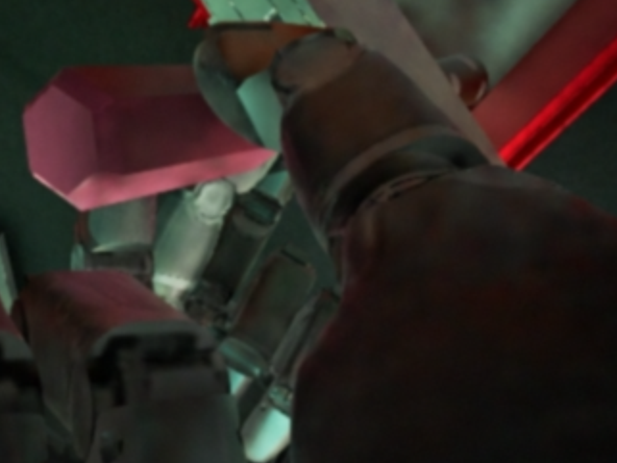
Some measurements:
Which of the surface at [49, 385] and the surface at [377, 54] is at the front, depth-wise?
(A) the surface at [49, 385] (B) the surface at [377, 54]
A
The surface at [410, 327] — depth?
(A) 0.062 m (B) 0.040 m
A
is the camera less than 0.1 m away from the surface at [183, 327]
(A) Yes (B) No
A
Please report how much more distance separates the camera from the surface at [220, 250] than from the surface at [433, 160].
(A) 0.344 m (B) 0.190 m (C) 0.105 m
B
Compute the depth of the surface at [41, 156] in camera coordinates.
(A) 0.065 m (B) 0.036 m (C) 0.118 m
C
